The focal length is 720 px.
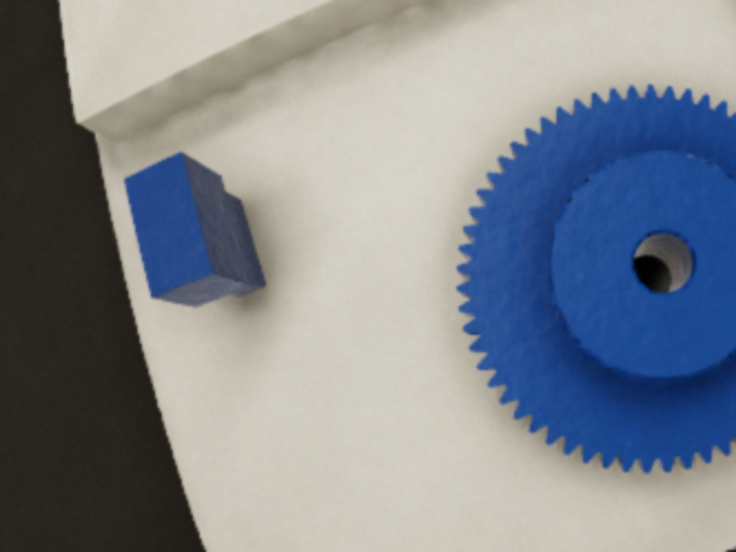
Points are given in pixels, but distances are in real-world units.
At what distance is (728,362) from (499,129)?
0.06 m

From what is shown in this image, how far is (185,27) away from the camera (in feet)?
0.42

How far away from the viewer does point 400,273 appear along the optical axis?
0.12 m

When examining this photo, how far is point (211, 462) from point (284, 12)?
0.271ft

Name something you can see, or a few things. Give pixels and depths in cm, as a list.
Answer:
- large blue gear (546, 216): 11.0 cm

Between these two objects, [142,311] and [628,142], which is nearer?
[628,142]

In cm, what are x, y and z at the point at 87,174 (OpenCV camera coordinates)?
(-6.3, -2.1, 15.2)

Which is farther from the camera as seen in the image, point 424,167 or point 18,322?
point 18,322

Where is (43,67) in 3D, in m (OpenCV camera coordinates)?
(-0.081, -0.049, 0.161)

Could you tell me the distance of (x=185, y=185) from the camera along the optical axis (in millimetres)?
110

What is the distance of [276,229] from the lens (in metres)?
0.13

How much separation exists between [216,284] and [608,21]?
0.08 m

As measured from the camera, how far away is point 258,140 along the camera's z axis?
0.14 metres

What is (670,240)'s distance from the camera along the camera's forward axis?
0.10m

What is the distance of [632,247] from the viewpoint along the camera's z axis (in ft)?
0.32

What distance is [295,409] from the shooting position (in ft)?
0.42

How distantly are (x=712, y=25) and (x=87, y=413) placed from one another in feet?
0.48
